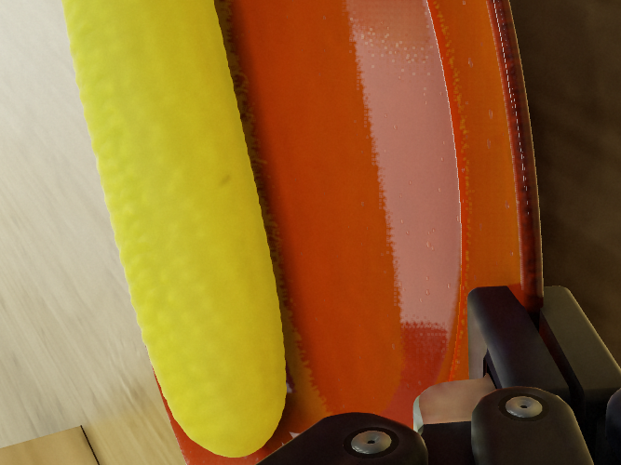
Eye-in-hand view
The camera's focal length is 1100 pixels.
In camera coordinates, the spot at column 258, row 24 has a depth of 291 millimeters.
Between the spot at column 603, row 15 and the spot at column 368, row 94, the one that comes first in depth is the spot at column 603, row 15.
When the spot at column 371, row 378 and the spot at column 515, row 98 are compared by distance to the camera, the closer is the spot at column 515, row 98.
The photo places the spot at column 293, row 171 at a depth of 287 millimeters.
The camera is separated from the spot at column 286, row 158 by 290 millimeters.
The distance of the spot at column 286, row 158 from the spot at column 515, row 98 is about 141 millimeters.
